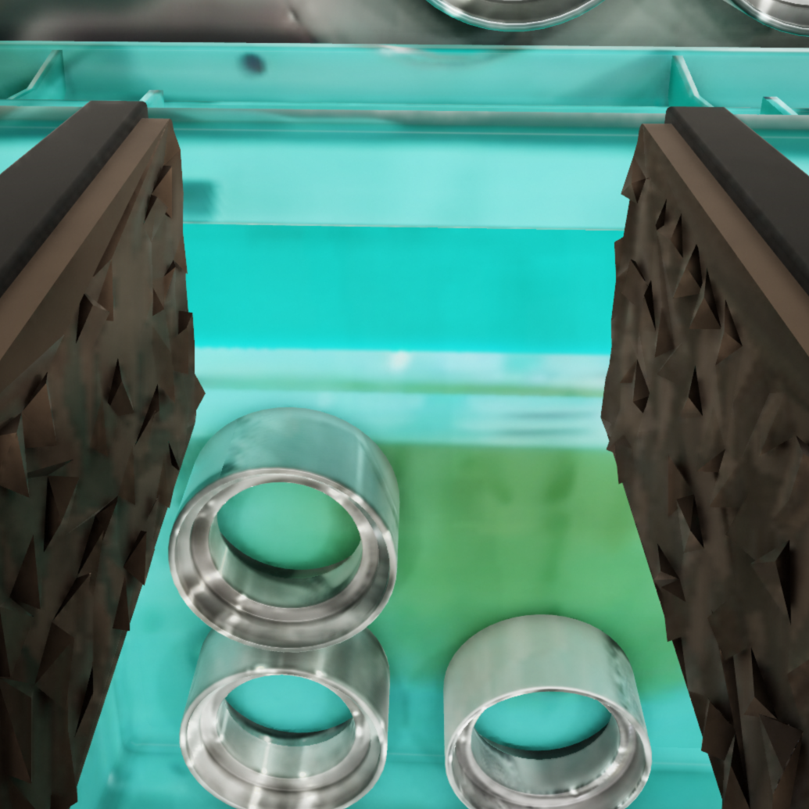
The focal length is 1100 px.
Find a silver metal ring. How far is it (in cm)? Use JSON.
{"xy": [491, 786], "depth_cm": 40.6}
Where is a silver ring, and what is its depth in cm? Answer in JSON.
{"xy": [477, 2], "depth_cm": 28.2}
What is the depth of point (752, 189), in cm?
6.0
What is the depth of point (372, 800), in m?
0.422
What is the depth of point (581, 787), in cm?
40.5
